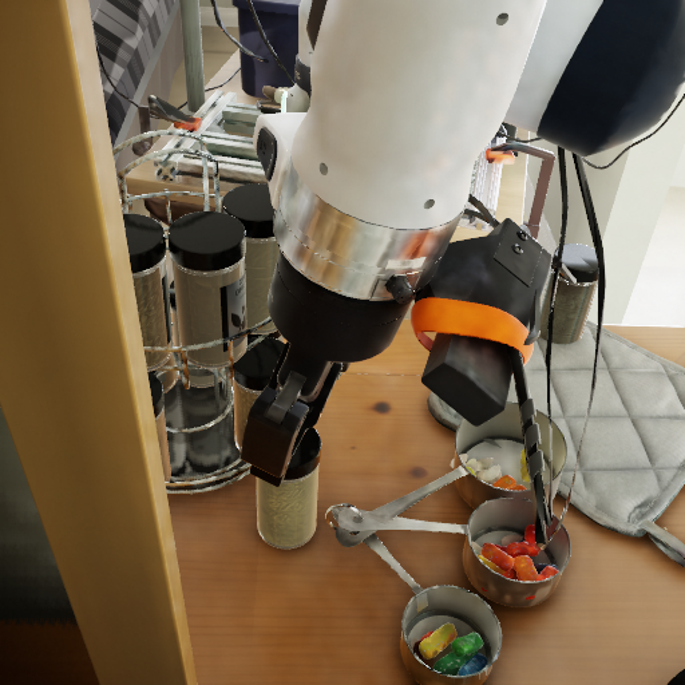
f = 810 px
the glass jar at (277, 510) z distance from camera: 55.6 cm
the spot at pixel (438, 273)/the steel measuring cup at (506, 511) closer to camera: The spot at pixel (438, 273)
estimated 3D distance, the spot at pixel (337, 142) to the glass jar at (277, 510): 29.3 cm
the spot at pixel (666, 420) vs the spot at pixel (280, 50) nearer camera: The spot at pixel (666, 420)
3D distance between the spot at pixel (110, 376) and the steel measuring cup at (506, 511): 41.2 cm
